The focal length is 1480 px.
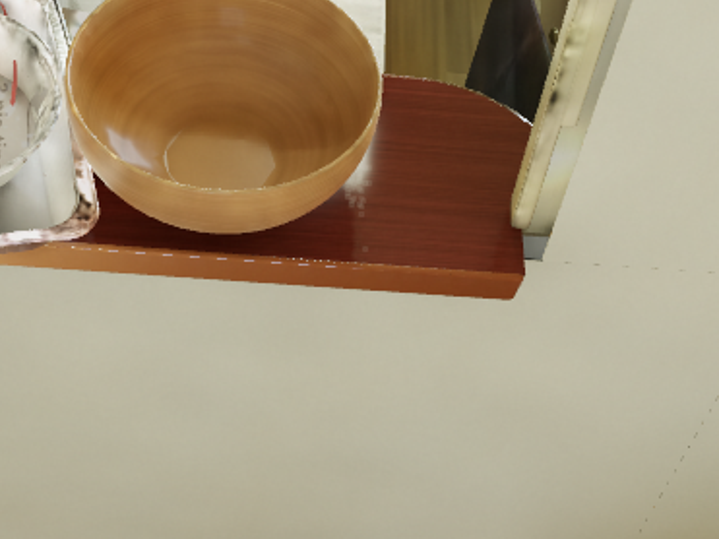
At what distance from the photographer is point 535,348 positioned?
5.169 ft

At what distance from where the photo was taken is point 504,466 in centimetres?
179.2

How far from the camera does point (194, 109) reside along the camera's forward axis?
4.717ft

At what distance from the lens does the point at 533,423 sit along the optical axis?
1.708 metres

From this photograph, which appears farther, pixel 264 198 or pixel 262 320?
pixel 262 320

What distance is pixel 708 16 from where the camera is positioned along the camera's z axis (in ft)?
3.838

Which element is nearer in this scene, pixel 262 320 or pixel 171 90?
pixel 171 90

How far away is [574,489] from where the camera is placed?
6.044ft

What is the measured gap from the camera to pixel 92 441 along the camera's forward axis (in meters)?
1.741

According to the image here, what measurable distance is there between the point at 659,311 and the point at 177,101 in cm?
53.5

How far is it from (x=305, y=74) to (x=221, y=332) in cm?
29.5

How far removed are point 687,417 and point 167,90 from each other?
712mm

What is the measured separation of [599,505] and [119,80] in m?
0.859

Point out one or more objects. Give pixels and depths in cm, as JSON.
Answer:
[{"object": "wooden bowl", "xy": [225, 86], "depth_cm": 144.6}]

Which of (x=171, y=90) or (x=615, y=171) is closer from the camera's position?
(x=615, y=171)

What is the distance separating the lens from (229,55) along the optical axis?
1445 millimetres

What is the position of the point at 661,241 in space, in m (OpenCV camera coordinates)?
(0.293, -0.027, 1.418)

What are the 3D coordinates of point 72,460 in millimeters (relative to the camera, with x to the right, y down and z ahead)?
(-338, 225, 1780)
